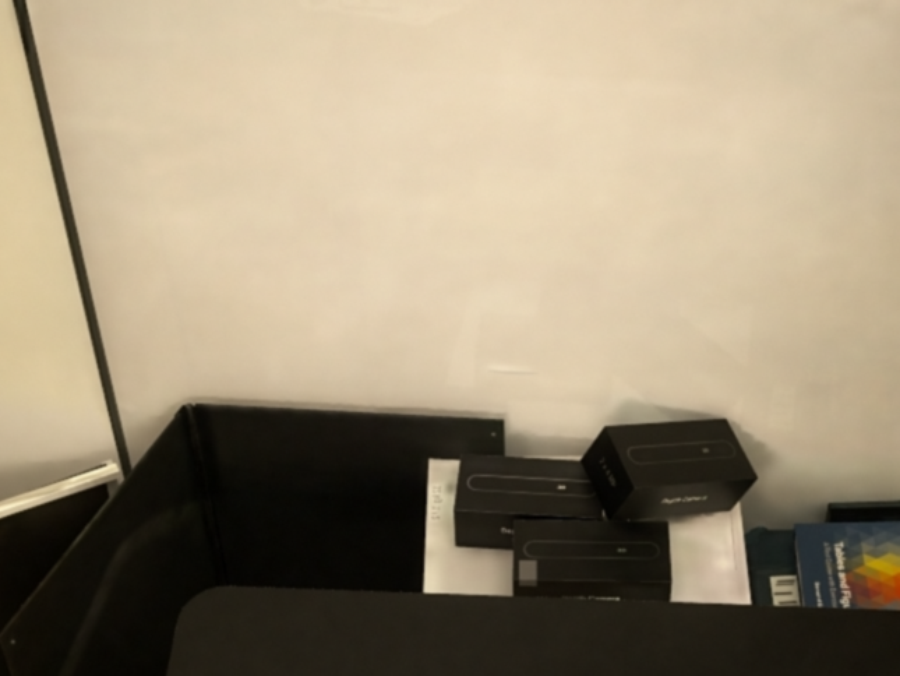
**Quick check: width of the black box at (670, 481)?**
Something like 0.13 m.

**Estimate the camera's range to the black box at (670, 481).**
Roughly 2.40 m from the viewpoint.

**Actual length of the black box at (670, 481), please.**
Somewhere around 0.22 m.

